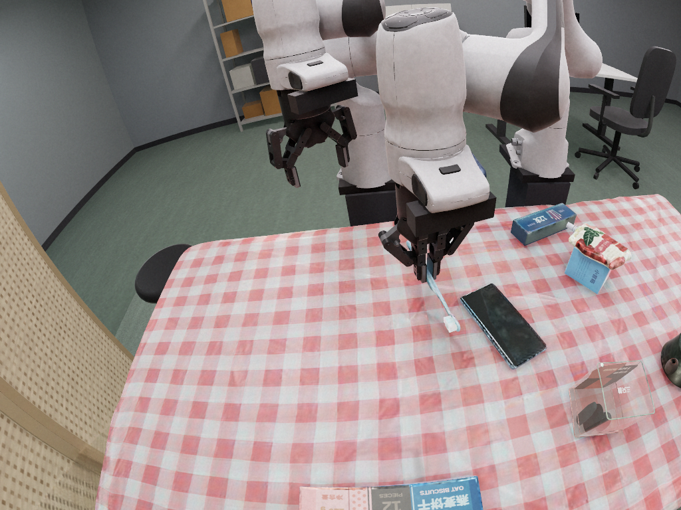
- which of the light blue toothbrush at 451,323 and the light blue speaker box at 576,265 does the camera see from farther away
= light blue speaker box
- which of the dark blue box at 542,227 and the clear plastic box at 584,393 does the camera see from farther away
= dark blue box
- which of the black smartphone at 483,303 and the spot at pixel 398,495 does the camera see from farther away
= black smartphone at 483,303
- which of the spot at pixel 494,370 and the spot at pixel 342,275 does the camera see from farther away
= spot at pixel 342,275
